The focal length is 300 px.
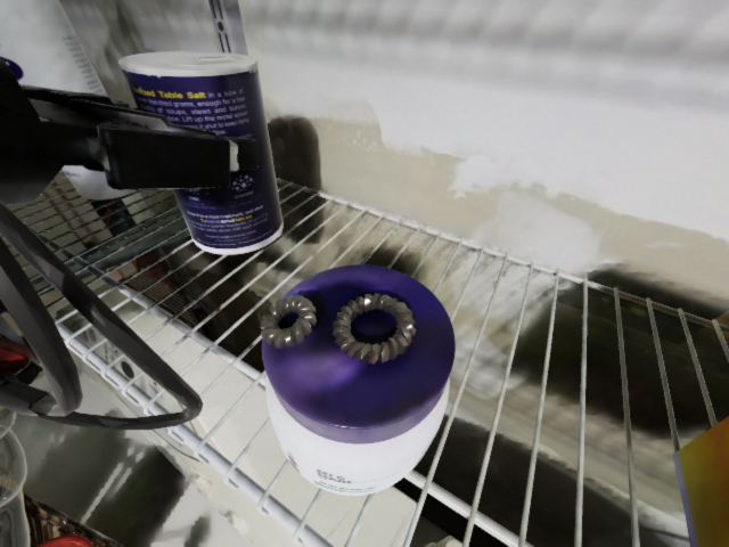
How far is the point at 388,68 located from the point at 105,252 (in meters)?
0.359

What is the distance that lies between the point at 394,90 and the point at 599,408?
517 mm

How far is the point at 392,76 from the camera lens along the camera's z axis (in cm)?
30.5

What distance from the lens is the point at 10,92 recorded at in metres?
0.124

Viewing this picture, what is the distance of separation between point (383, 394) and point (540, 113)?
0.928 feet

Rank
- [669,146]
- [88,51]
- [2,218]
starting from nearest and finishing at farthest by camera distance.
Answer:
[2,218]
[669,146]
[88,51]

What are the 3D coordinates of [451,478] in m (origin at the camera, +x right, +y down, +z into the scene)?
(0.261, 0.612, 0.887)

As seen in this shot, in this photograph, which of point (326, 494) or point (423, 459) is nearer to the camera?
point (326, 494)

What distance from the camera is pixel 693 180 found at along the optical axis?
0.790 feet

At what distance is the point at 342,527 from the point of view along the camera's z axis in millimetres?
335

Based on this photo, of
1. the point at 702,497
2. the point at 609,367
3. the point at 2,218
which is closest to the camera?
the point at 2,218

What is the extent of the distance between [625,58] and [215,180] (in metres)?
0.303

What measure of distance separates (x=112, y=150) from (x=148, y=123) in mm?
46

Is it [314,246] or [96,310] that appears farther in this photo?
[314,246]

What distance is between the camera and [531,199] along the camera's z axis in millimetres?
310

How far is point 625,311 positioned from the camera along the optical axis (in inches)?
13.03

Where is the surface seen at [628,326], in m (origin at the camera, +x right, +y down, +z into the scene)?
(0.303, 0.061, 0.340)

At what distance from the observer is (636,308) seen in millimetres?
323

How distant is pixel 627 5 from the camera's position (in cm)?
20.5

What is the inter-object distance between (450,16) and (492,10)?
34mm

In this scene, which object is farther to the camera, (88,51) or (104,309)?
(88,51)

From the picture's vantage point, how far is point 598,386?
41.3 centimetres

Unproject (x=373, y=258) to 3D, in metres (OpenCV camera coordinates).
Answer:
(0.014, -0.025, 0.482)
